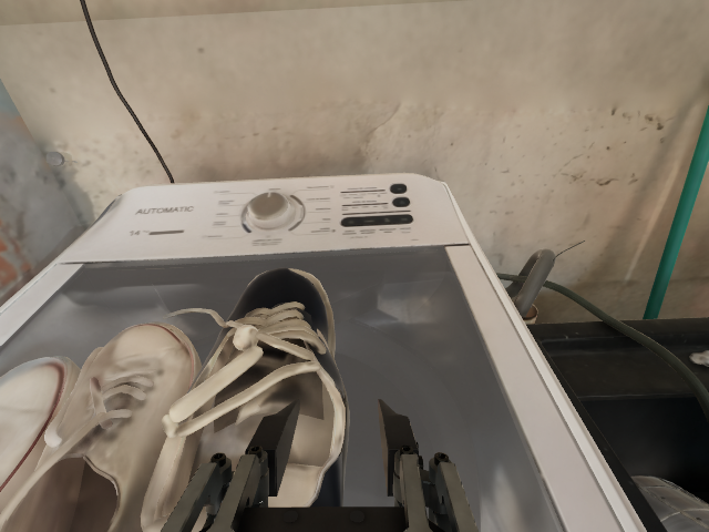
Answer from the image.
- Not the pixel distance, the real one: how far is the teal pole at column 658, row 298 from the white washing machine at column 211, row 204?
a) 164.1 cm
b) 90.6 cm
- b)
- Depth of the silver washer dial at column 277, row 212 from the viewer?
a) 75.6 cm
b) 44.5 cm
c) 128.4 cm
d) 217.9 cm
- b)
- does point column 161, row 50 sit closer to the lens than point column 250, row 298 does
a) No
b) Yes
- a)
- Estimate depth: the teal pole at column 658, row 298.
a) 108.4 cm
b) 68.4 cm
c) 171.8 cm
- b)
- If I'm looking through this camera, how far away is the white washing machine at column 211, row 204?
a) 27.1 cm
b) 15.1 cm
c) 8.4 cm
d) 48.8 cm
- d)
